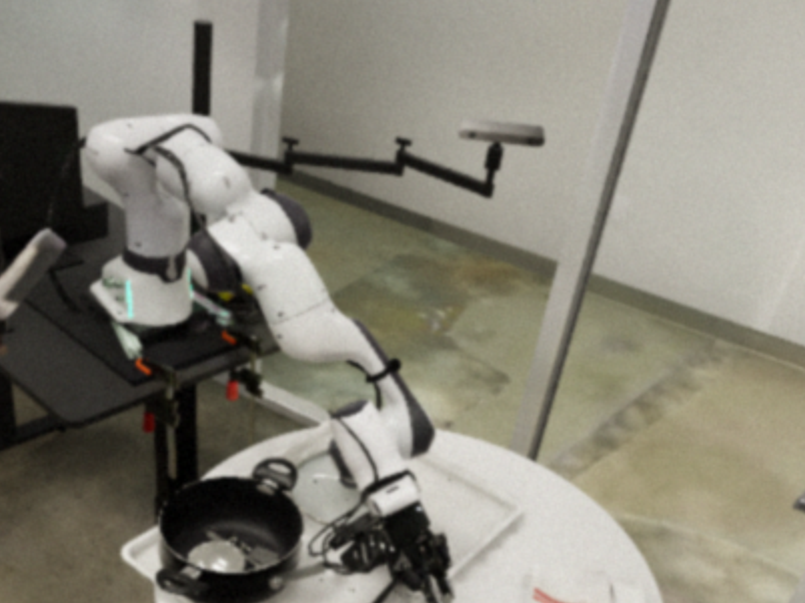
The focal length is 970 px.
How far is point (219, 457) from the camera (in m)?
3.098
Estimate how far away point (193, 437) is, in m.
2.071
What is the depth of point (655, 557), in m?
2.953
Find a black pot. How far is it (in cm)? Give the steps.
Location: (207, 501)
Edges: (158, 532), (304, 532)
Size in pixels = 304 − 158 = 146 px
Physical size ≈ 25.1 cm
Depth = focal length × physical size / size in pixels = 970 × 25.1 / 146 = 166.8 cm
